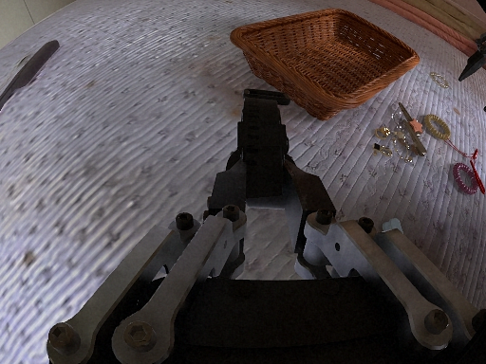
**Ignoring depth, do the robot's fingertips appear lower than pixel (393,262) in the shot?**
no

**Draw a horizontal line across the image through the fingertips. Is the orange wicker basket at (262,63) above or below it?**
above

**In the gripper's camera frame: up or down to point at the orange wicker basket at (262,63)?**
up

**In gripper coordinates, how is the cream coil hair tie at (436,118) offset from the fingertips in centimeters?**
30.7 to the right, then 0.4 up, then 19.9 forward

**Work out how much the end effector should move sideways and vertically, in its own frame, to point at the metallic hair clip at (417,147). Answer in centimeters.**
22.4 to the right, then 3.1 down

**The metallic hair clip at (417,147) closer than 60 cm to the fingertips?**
yes

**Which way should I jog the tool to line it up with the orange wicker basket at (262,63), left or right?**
right

